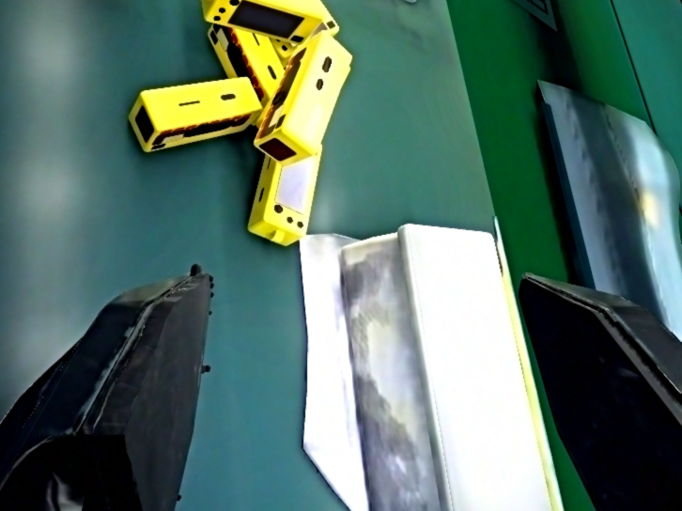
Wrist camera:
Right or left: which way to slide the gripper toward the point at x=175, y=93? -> left
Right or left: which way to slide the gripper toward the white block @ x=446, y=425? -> right
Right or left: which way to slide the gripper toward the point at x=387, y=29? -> right
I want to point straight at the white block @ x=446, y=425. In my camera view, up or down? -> down
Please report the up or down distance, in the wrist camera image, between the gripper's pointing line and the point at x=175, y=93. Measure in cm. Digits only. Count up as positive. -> 1.3
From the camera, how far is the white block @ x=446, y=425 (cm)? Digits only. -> 20.9
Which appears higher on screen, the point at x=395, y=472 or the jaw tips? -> the jaw tips
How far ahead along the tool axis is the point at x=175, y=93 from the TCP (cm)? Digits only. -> 14.0
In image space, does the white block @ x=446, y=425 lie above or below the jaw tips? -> below
